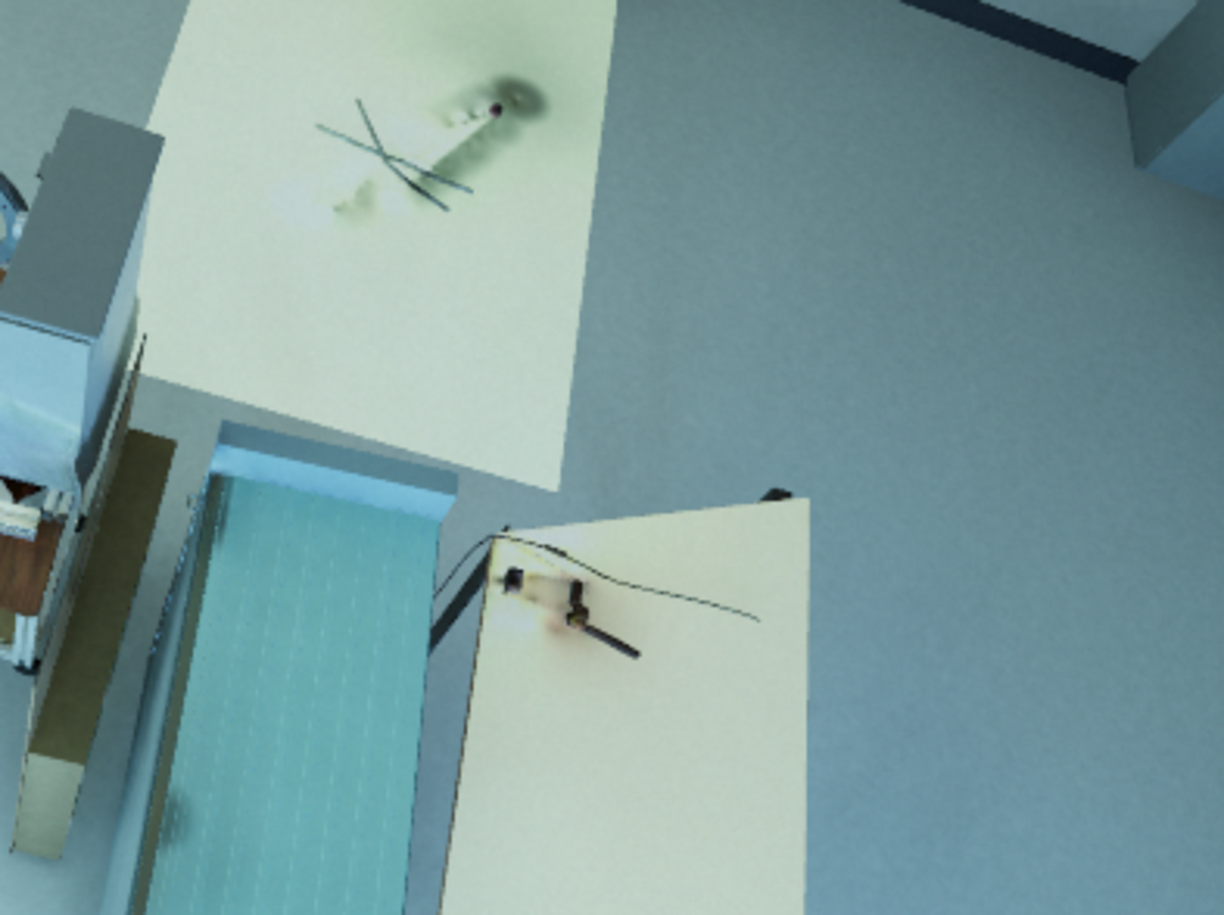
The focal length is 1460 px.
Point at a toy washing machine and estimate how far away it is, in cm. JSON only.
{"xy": [42, 396], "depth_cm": 207.9}
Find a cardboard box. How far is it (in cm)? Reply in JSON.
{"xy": [101, 633], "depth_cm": 242.6}
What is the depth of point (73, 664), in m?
2.387
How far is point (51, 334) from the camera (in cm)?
194.3
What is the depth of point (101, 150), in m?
2.099
